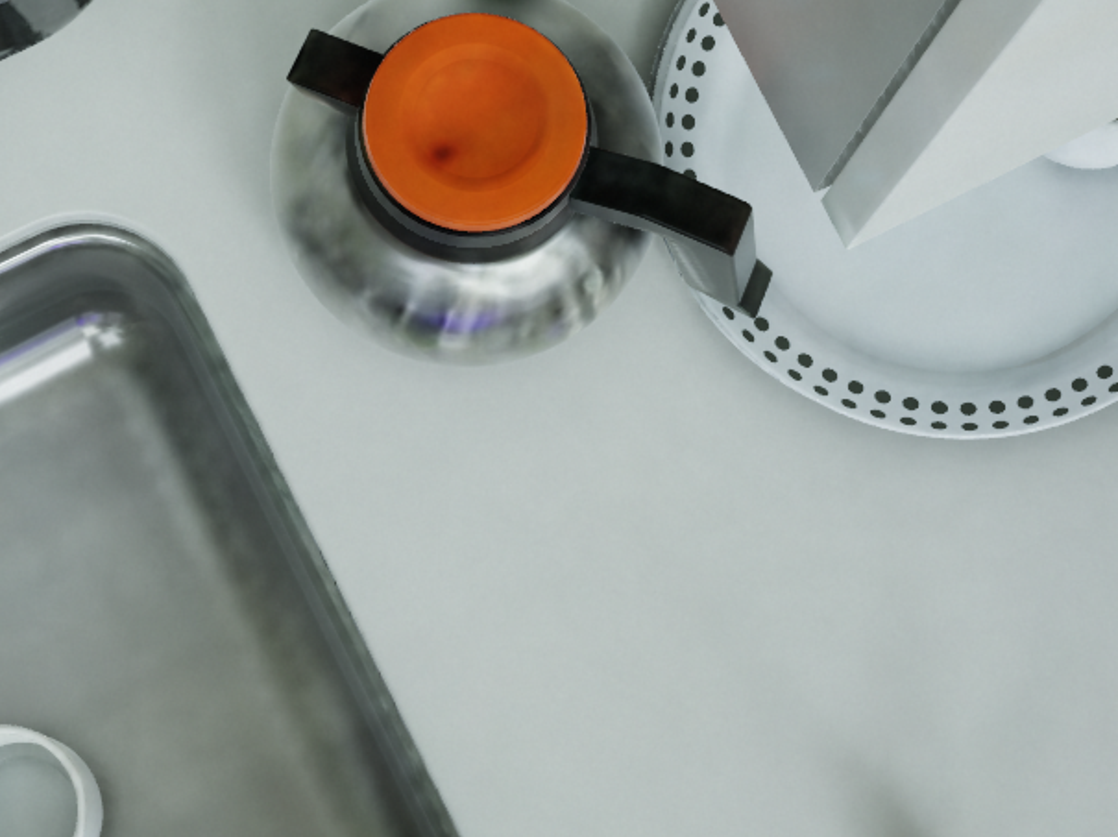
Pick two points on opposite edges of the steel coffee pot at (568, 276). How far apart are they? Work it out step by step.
True size: about 16.4 cm
Opposite edges: (273, 206), (659, 136)
Apparent size = sqrt((659 - 273)^2 + (206 - 136)^2) = 392 px
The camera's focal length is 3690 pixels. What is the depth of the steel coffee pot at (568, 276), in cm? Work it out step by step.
Distance = focal length * true size / apparent size = 3690 * 16.4 / 392 = 154.4 cm
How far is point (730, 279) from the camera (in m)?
1.521
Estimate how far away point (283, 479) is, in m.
1.649
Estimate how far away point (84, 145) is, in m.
1.665
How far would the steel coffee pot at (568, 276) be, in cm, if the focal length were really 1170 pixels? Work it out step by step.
Distance = focal length * true size / apparent size = 1170 * 16.4 / 392 = 48.9 cm
